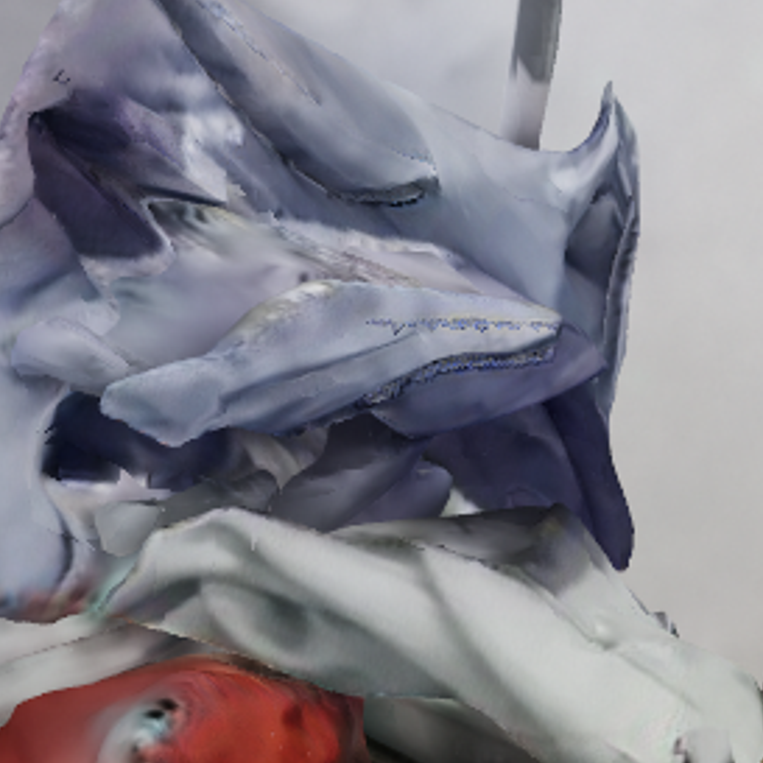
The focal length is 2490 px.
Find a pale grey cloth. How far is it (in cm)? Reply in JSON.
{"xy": [565, 697], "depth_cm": 112.0}
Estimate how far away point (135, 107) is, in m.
1.129
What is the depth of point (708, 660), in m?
1.134
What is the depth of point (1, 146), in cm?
107.8
